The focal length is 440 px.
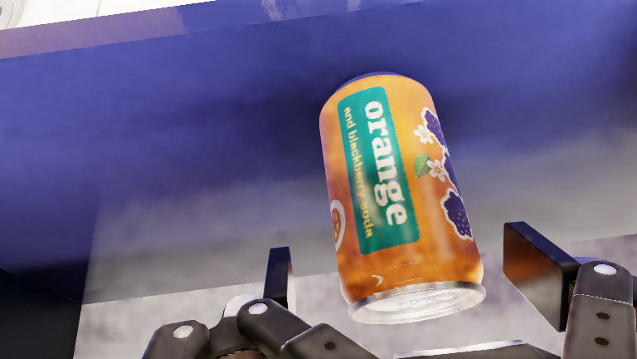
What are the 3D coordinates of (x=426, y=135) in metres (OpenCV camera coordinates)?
(0.045, -0.018, 0.184)

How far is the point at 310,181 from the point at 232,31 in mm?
131

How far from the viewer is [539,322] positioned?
16.51 inches

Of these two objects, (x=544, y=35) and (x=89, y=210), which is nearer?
(x=544, y=35)

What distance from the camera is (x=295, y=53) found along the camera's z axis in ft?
0.627

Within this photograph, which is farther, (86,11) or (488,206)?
(86,11)

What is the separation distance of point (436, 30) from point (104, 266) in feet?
1.095

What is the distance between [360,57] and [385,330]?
309 millimetres

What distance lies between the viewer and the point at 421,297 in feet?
0.545

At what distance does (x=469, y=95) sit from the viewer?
22.9 centimetres

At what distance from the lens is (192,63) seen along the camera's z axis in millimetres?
190

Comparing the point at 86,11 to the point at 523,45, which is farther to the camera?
the point at 86,11

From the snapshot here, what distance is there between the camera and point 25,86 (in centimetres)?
19.1

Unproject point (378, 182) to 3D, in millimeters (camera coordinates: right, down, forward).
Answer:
(23, 1, 171)

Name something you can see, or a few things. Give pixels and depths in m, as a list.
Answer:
- orange soda can (428, 263): 0.153 m

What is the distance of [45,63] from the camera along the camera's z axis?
18.1 centimetres

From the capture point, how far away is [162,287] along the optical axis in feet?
1.459

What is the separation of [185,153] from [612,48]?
0.224 m
